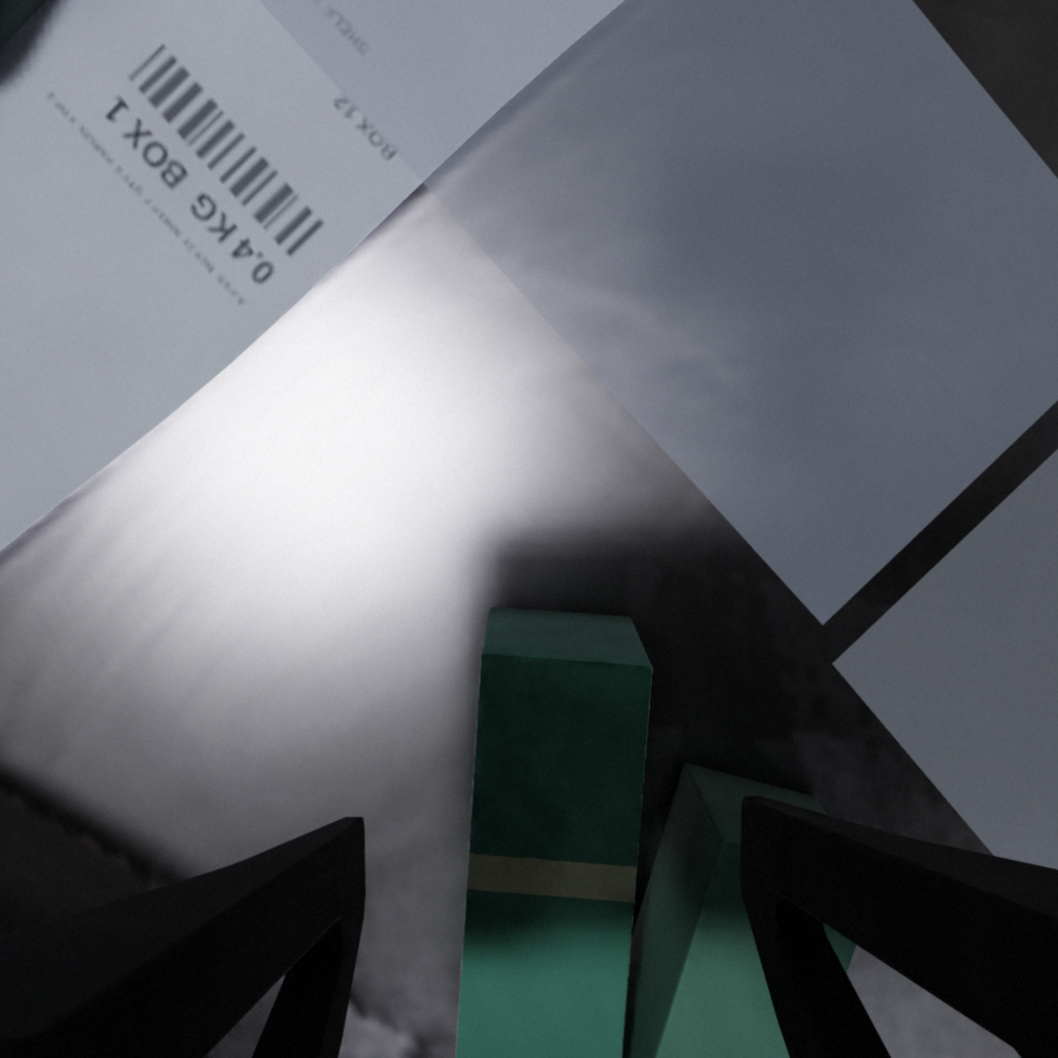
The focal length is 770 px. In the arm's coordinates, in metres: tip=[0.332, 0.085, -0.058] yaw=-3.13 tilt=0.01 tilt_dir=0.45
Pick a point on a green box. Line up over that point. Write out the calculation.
Green box: pixel (573, 979)
Going straight down, the gripper lands at: (545, 762)
Gap right in the image ≈ 0.006 m
Gap up in the image ≈ -0.041 m
Image right, in the arm's axes = (cos(yaw), sin(yaw)) = (cos(-3.13), sin(-3.13)) = (-1.000, -0.012)
Image up, in the arm's axes = (-sin(yaw), cos(yaw)) = (0.012, -1.000)
Move = gap right × image right + gap up × image up = 0.006 × (-1.000, -0.012) + (-0.041) × (0.012, -1.000) = (-0.006, 0.041) m
Target = tip + move = (0.332, 0.085) + (-0.006, 0.041) = (0.326, 0.126) m
Length of the move = √((-0.006)² + 0.041²) = 0.041 m
Lined up already (within 0.02 m)? 0.041 ≥ 0.02, so no
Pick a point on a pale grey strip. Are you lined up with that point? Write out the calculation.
Pale grey strip: pixel (782, 81)
Going straight down, the gripper lands at: (545, 762)
Gap right in the image ≈ 0.047 m
Gap up in the image ≈ 0.128 m
Image right, in the arm's axes = (cos(yaw), sin(yaw)) = (cos(-3.13), sin(-3.13)) = (-1.000, -0.012)
Image up, in the arm's axes = (-sin(yaw), cos(yaw)) = (0.012, -1.000)
Move = gap right × image right + gap up × image up = 0.047 × (-1.000, -0.012) + 0.128 × (0.012, -1.000) = (-0.045, -0.129) m
Target = tip + move = (0.332, 0.085) + (-0.045, -0.129) = (0.287, -0.044) m
Length of the move = √((-0.045)² + (-0.129)²) = 0.137 m
Lined up (within 0.02 m)? 0.137 ≥ 0.02, so no
